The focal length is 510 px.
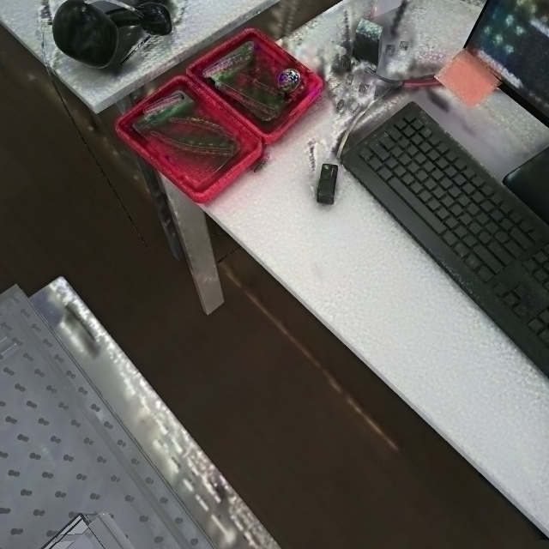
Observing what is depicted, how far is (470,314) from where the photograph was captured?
26.16 inches

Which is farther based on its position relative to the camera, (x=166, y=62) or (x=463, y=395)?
(x=166, y=62)

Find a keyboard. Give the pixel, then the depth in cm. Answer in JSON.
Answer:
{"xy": [422, 171], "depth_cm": 74.1}

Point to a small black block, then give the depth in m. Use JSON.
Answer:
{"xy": [327, 185], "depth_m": 0.723}

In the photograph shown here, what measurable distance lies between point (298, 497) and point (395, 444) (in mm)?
271

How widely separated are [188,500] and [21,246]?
1199 millimetres

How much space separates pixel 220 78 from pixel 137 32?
19.7cm

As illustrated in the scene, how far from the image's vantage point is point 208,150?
2.469ft

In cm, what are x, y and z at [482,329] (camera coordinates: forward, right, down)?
(65.5, 26.7, 7.1)

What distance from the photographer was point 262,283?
57.61 inches

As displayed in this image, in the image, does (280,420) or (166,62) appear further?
(280,420)

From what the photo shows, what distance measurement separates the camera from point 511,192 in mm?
726

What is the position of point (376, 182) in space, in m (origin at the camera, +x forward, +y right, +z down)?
(0.742, 0.148, -0.134)

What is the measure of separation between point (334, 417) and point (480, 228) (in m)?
0.747

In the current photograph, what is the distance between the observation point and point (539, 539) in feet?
3.872

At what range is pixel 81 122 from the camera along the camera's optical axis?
5.655ft

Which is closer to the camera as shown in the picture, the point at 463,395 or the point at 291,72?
the point at 463,395

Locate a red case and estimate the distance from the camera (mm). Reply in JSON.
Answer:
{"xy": [207, 123], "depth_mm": 783}

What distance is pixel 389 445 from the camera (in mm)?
1269

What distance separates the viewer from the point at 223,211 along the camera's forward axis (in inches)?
28.80
